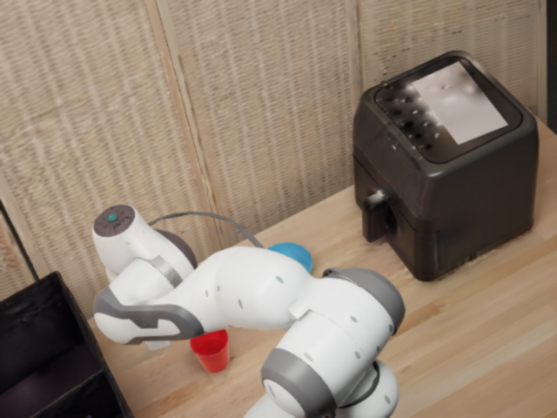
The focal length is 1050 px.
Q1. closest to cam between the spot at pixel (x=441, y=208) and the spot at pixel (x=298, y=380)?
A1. the spot at pixel (x=298, y=380)

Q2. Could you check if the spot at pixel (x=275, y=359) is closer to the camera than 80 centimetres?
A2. no

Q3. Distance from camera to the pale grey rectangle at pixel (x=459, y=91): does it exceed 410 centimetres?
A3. no

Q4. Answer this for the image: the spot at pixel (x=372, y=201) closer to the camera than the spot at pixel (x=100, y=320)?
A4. no

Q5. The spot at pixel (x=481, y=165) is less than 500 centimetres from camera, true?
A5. yes

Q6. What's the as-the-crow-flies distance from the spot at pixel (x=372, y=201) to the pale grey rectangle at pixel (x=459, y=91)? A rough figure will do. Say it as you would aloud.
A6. twenty-eight centimetres

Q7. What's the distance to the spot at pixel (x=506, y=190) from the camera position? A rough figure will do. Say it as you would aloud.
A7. two hundred nine centimetres

